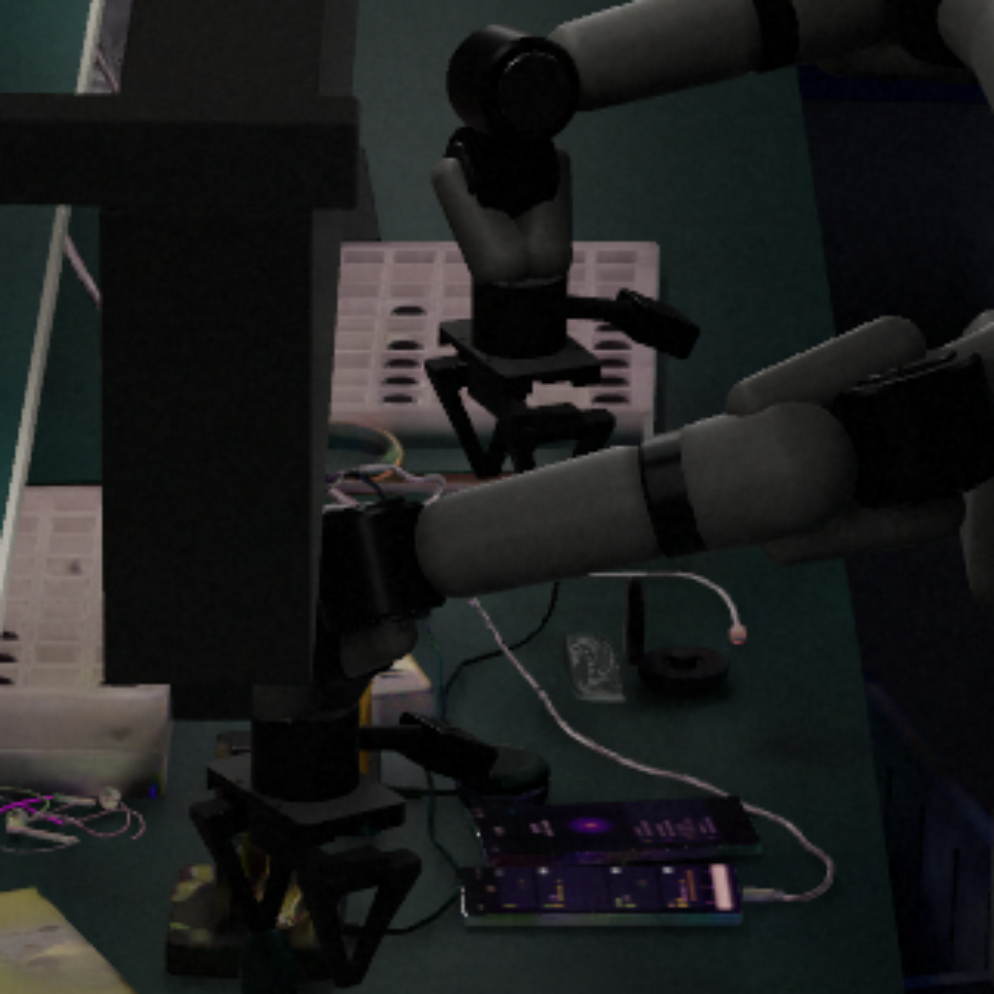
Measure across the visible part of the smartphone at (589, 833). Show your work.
Real size ≈ 16.3 cm
Opposite edges: (474, 838), (752, 826)
Size in the image = √((752 - 474)² + (838 - 826)²) = 278 px
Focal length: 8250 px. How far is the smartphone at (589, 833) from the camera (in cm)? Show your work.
Distance = focal length · real size / size in the image = 8250 · 16.3 / 278 = 483.7 cm
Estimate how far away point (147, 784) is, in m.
4.809
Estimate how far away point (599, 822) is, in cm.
476.6
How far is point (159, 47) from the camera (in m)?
2.863
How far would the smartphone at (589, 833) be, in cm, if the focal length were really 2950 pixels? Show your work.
Distance = focal length · real size / size in the image = 2950 · 16.3 / 278 = 173.0 cm
